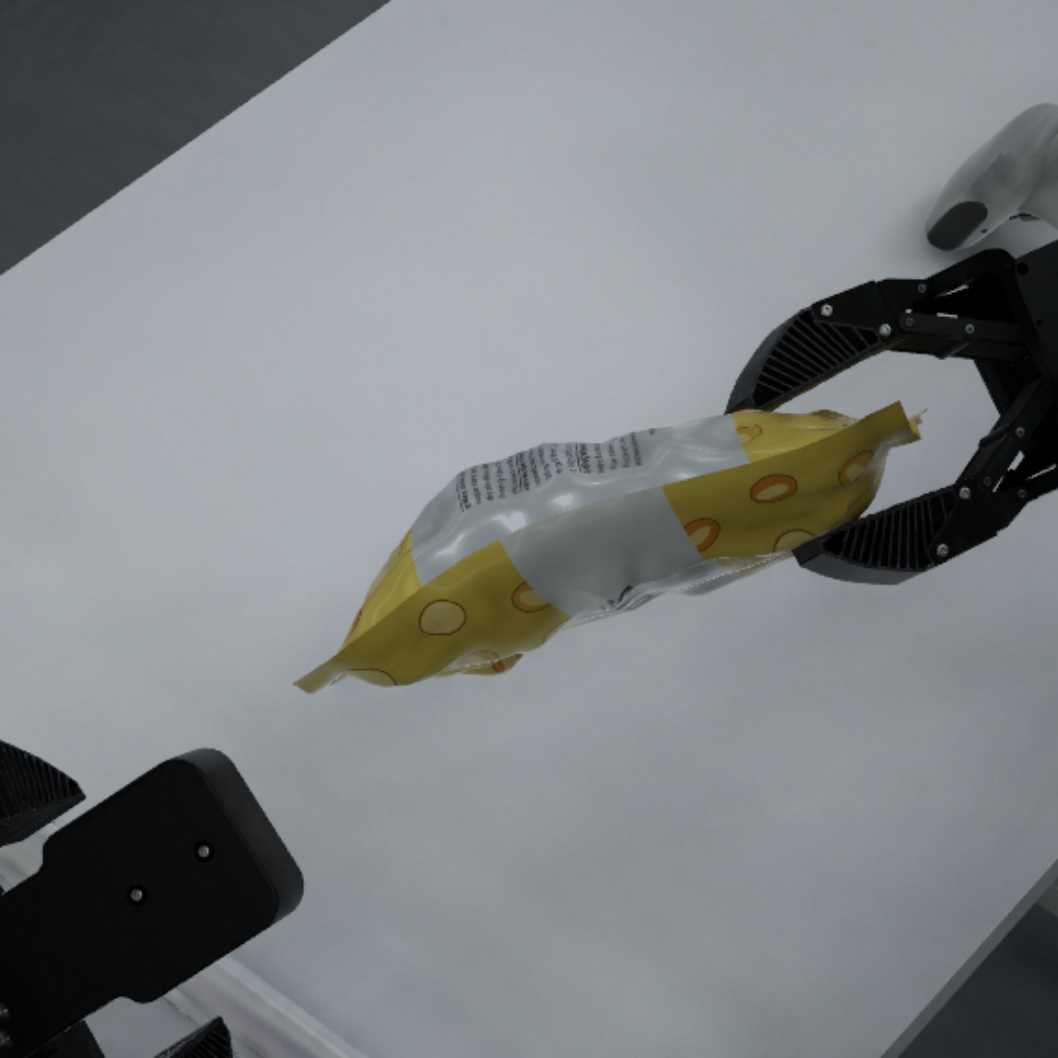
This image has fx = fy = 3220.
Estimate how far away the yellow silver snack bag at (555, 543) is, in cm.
114.0
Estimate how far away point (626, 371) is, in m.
1.601
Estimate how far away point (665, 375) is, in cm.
160.1
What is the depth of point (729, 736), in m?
1.450
